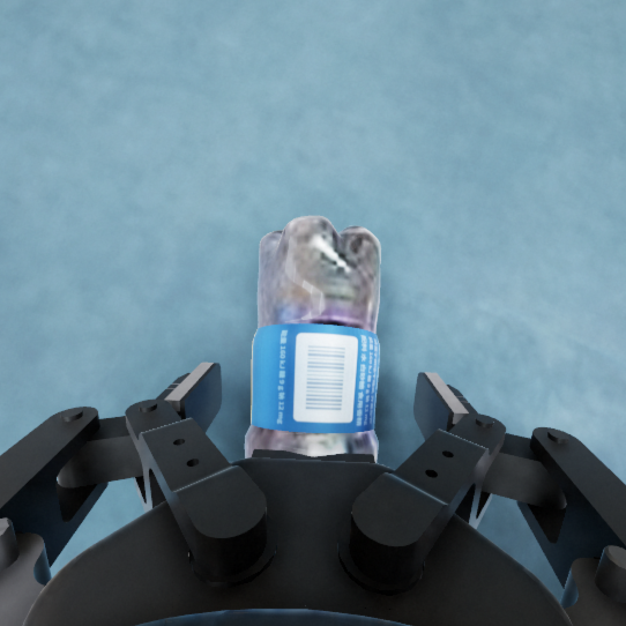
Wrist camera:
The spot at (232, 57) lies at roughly 22.7 centimeters from the camera.
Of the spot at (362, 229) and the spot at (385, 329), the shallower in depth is the spot at (362, 229).
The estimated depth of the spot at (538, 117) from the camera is 21.4 centimeters.
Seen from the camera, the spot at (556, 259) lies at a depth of 19.2 centimeters.
